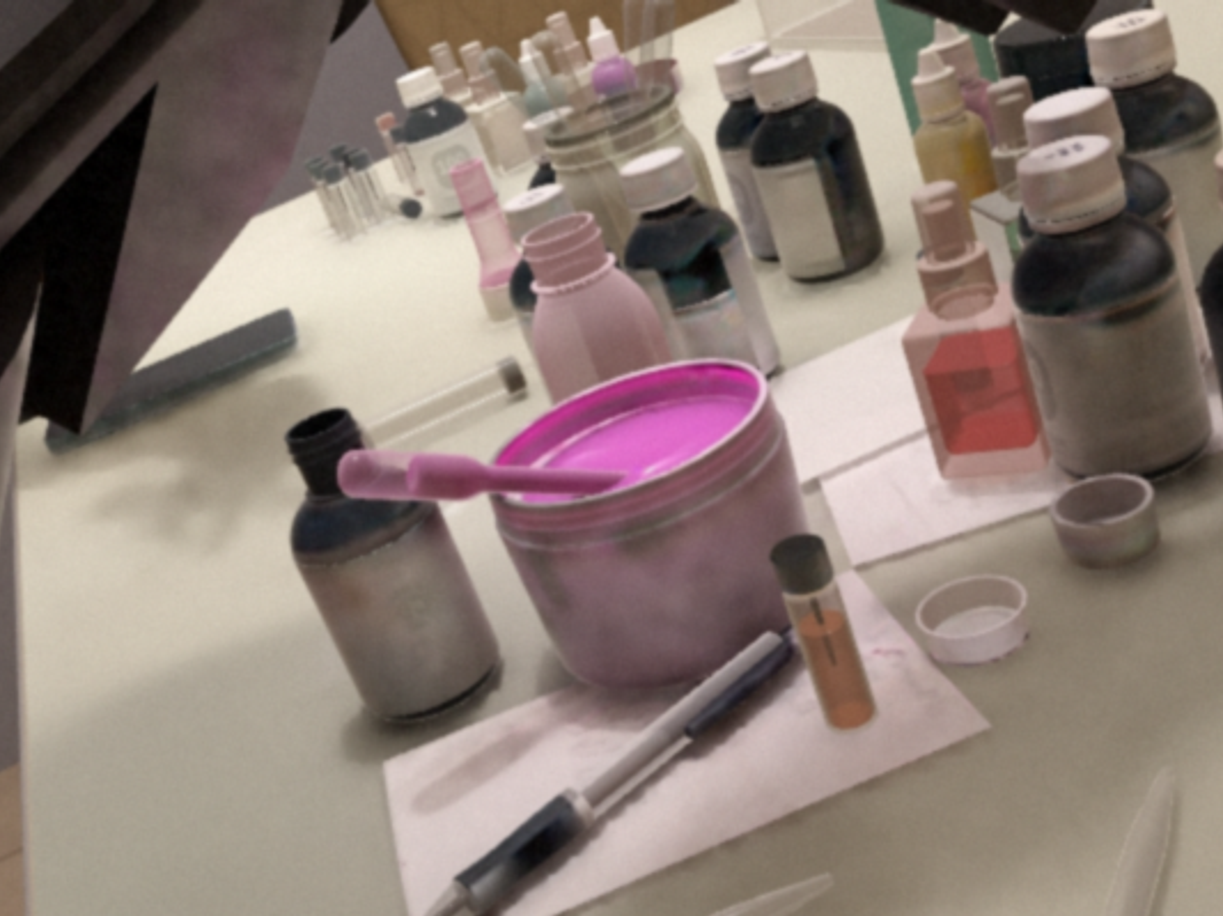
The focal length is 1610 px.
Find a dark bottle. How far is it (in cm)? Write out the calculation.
Position in the image: (393, 611)
Edges: (311, 415), (448, 709)
Span in the image = √((448 − 311)² + (709 − 415)²) = 324 px
Physical span ≈ 10.3 cm
Distance = focal length × physical span / span in the image = 1610 × 10.3 / 324 = 51.2 cm
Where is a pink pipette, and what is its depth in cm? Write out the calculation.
Position in the image: (386, 476)
Edges: (337, 472), (614, 485)
Span in the image = √((614 − 337)² + (485 − 472)²) = 277 px
Physical span ≈ 8.6 cm
Distance = focal length × physical span / span in the image = 1610 × 8.6 / 277 = 50.0 cm
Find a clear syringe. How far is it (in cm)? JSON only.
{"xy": [402, 428], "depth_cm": 73.8}
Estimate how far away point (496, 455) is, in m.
0.512
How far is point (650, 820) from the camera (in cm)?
42.4
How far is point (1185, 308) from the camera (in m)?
0.473
